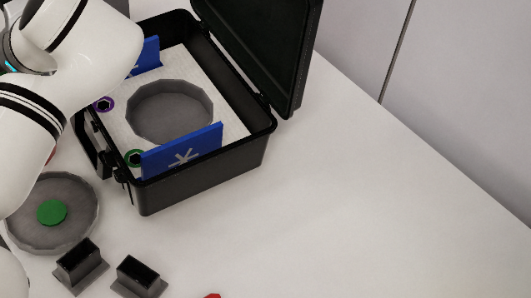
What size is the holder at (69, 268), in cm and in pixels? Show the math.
Physical size ≈ 6.6 cm
Opposite edges: (61, 283), (99, 250)
Size in pixels = sqrt((99 - 61)^2 + (283 - 250)^2) = 50 px
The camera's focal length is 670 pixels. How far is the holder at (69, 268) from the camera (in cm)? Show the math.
Depth = focal length * physical size / size in pixels = 670 * 6.6 / 50 = 88.4 cm
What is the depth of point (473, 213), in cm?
93.5
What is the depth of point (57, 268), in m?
0.83
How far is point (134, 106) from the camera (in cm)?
101.0
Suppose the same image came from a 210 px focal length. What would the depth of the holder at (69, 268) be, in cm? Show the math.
Depth = focal length * physical size / size in pixels = 210 * 6.6 / 50 = 27.7 cm
